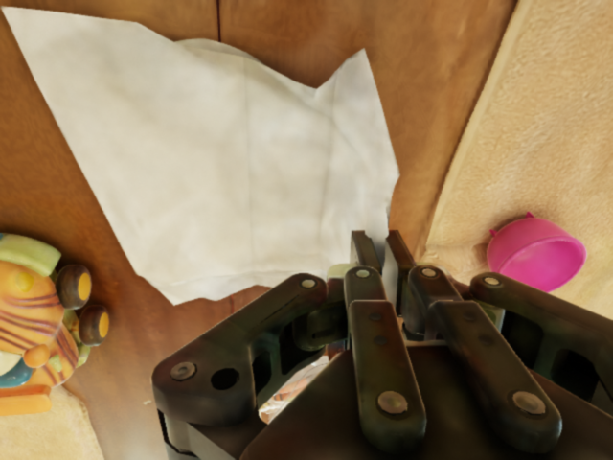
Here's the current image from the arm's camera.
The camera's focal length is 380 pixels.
[request] I'd like the distance from the camera to the pink cup seen at <551, 258>.
[reply] ~0.279 meters
[request] For this image, determine the depth of the white tissue sheet seen at <146, 122>.
[reply] ~0.197 meters
[request] How far does the camera sit from the spot at <2, 390>?
[reply] ~0.254 meters
[request] Can you tell me which is farther away, the spot at <348, 351> or the spot at <21, 46>?
[reply] the spot at <21, 46>
